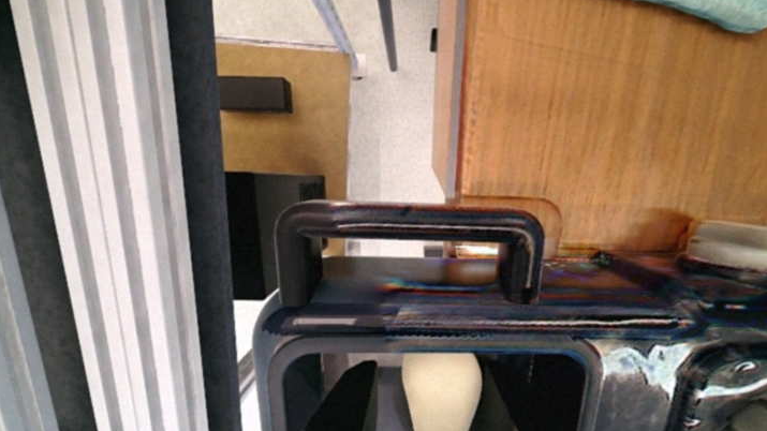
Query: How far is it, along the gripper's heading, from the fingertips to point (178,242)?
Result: 33 millimetres in the pointing direction.
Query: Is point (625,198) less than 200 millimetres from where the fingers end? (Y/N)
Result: Y.
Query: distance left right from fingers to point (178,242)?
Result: It comes to 115 millimetres to the left.
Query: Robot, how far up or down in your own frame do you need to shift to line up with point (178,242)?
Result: 49 millimetres up.
